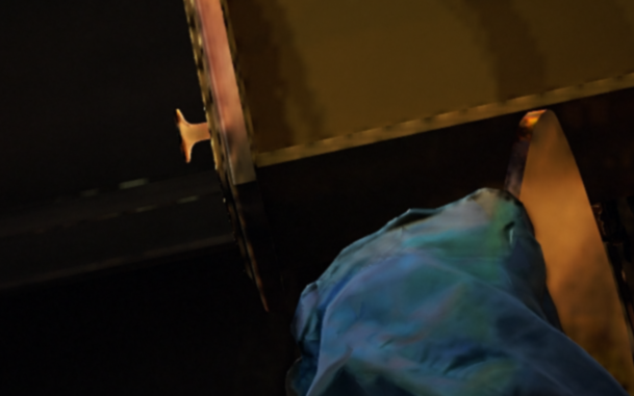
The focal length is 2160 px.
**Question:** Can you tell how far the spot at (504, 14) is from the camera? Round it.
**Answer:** around 132 cm

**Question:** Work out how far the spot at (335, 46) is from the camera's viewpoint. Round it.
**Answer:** around 132 cm

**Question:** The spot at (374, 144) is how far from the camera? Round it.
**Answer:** around 115 cm

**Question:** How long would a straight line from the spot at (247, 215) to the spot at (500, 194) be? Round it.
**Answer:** around 21 cm

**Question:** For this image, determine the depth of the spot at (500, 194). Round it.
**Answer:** around 99 cm

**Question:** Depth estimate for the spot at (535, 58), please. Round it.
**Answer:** around 130 cm

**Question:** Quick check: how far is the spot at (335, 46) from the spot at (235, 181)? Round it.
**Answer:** around 21 cm

